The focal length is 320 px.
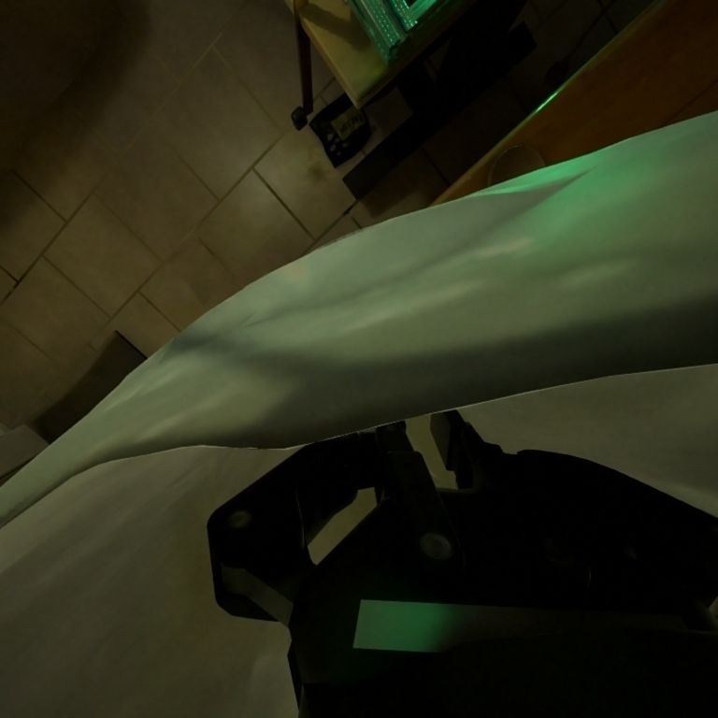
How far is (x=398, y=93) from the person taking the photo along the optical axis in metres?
1.02

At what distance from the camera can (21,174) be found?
3.600 feet

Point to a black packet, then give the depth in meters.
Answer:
[353,131], 1.030 meters

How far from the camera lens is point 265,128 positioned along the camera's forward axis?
3.446 ft

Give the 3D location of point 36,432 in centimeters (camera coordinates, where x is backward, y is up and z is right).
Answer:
(-136.3, -31.2, -136.8)

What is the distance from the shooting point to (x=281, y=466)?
0.324ft

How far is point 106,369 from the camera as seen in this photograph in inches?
50.19

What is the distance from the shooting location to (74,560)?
68 mm

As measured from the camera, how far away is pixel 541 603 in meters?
0.06

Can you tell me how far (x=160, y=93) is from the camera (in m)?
1.03

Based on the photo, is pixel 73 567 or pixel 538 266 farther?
pixel 73 567

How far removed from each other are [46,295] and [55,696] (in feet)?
5.33

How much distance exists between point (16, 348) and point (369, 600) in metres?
1.82

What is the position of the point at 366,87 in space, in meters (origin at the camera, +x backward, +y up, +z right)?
(-0.394, 0.333, 0.010)

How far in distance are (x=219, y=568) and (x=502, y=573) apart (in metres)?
0.07

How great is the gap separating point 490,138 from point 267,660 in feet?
4.37

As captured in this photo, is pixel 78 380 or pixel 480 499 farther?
pixel 78 380
